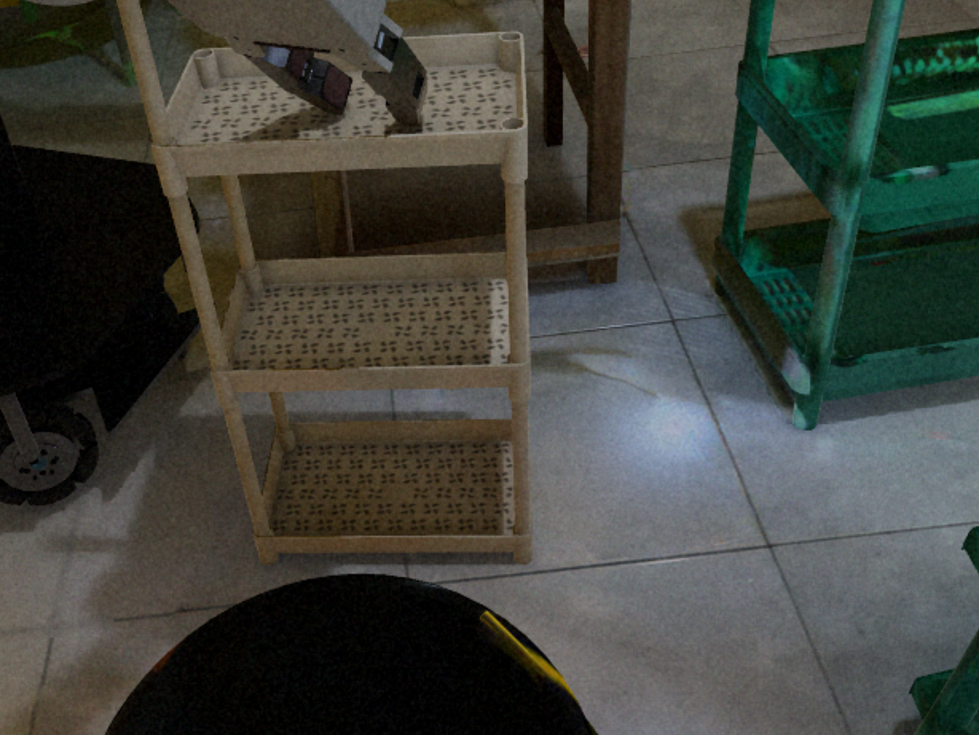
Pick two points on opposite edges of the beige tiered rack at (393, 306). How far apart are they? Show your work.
Physical span ≈ 31.7 cm
Opposite edges: (210, 371), (530, 368)
Span in the image = √((530 − 210)² + (371 − 368)²) = 320 px
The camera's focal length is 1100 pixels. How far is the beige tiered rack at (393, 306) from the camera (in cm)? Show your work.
Distance from the camera = focal length × physical span / span in the image = 1100 × 31.7 / 320 = 109.0 cm
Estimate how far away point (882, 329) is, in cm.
145.7
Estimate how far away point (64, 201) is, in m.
1.484
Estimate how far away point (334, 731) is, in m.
0.699
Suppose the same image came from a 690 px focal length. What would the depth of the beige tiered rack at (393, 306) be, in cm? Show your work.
Distance from the camera = focal length × physical span / span in the image = 690 × 31.7 / 320 = 68.4 cm
